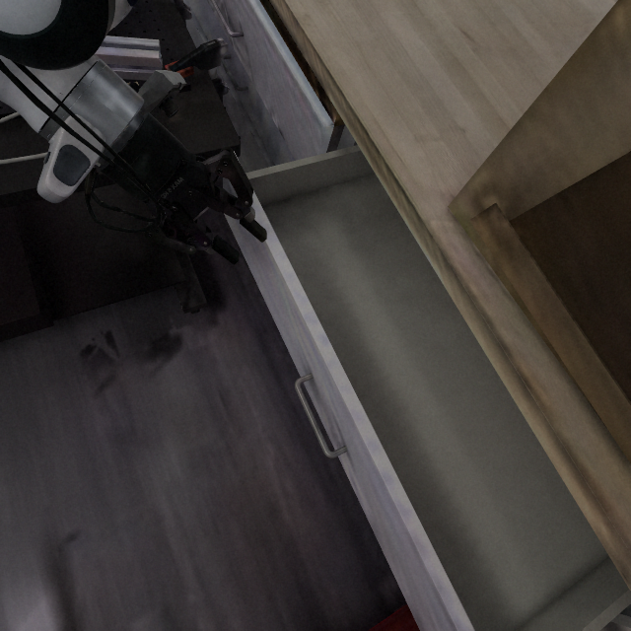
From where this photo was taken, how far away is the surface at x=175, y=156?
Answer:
approx. 41.9 cm
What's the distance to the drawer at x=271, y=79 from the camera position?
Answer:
approx. 78.9 cm
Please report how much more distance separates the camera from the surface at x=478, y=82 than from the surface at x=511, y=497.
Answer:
approx. 10.2 cm
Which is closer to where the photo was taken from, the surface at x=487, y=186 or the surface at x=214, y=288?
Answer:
the surface at x=487, y=186
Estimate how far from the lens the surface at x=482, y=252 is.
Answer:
approx. 57.2 cm
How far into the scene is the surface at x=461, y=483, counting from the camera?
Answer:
approx. 60.3 cm
